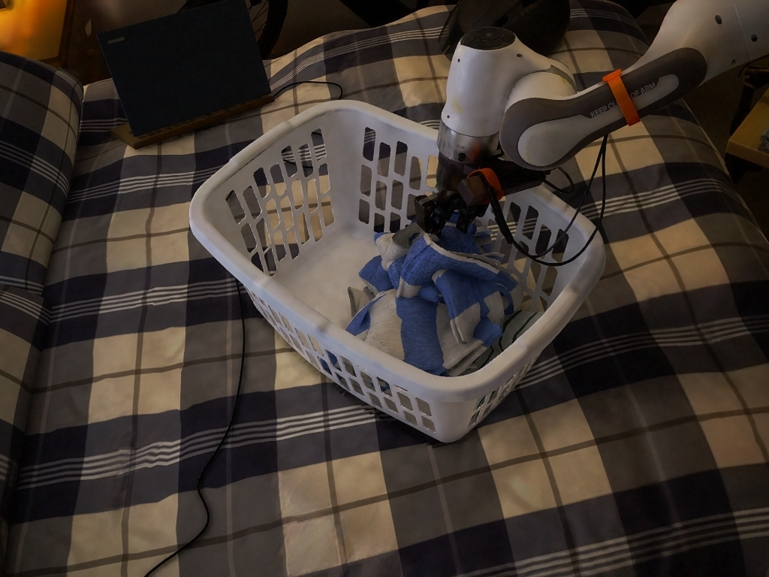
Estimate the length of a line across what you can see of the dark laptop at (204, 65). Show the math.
Real span ~ 32.1 cm
Endpoints: (117, 91), (259, 49)
Apparent span = sqrt((259 - 117)**2 + (91 - 49)**2) = 148 px
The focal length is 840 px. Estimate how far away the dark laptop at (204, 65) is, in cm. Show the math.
Distance from the camera = focal length * real span / apparent span = 840 * 32.1 / 148 = 182.2 cm
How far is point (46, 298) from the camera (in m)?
1.53
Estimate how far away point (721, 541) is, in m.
1.15
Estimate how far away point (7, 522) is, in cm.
125.0
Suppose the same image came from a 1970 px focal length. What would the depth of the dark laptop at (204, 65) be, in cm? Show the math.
Distance from the camera = focal length * real span / apparent span = 1970 * 32.1 / 148 = 427.3 cm
